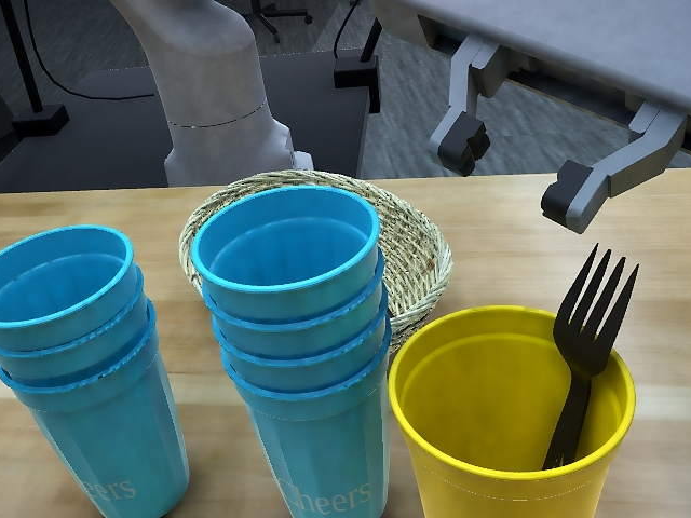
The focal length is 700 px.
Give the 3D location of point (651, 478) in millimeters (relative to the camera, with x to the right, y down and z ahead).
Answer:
(157, 113, 364)

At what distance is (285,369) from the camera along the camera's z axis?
272 millimetres

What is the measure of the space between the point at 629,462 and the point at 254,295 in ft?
0.782

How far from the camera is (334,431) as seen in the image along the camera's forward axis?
29.7 centimetres

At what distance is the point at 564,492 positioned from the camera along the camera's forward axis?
0.232 metres

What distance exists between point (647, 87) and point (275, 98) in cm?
93.5

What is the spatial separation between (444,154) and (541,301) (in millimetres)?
256

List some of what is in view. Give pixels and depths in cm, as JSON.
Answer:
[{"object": "blue cup", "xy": [346, 366], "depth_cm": 27.8}]

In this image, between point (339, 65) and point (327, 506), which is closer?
point (327, 506)

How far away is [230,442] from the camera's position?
0.415m

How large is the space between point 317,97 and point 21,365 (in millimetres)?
870

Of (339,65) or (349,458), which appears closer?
(349,458)

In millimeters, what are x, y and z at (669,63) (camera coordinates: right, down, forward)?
(105, -63, 230)

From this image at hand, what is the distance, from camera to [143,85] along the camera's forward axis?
48.73 inches

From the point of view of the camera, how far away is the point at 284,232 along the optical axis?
316 millimetres

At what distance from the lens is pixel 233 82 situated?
696 mm

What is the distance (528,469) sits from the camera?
329 mm

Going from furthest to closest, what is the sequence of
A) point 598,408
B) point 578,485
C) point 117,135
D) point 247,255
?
point 117,135 > point 247,255 > point 598,408 > point 578,485
